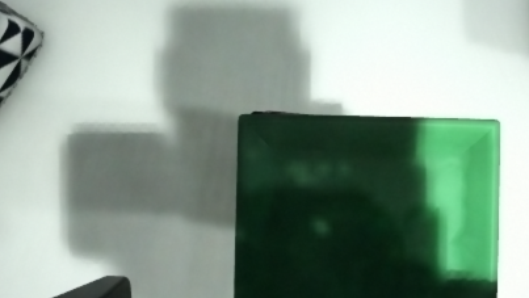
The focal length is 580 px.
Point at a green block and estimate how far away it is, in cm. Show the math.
Pixel: (362, 226)
Edge pixels: (235, 247), (498, 252)
Size in pixels = √((498 - 235)² + (252 - 247)²) = 263 px
Real size ≈ 5.3 cm
Depth = focal length × real size / size in pixels = 580 × 5.3 / 263 = 11.7 cm
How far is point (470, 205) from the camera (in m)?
0.12
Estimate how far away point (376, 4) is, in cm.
33.0
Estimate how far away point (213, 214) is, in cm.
33.1
